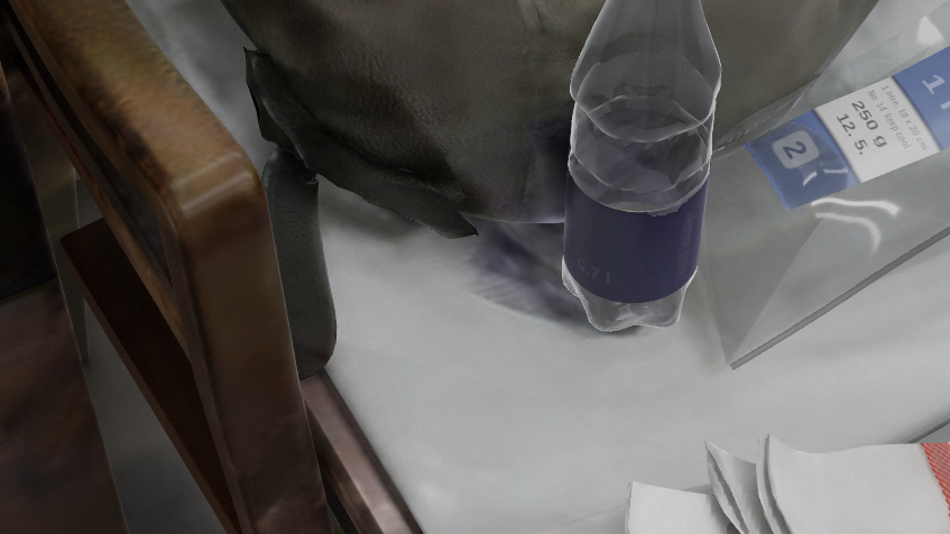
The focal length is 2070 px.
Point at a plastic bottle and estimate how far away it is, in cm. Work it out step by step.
Pixel: (642, 76)
Opposite edges: (571, 138), (712, 146)
Size in pixels = √((712 − 571)² + (146 − 138)²) = 141 px
Physical size ≈ 6.0 cm
Depth = focal length × physical size ÷ size in pixels = 2070 × 6.0 ÷ 141 = 88.1 cm
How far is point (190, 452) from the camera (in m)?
1.108
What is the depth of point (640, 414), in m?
0.960
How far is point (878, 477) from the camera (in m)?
0.717
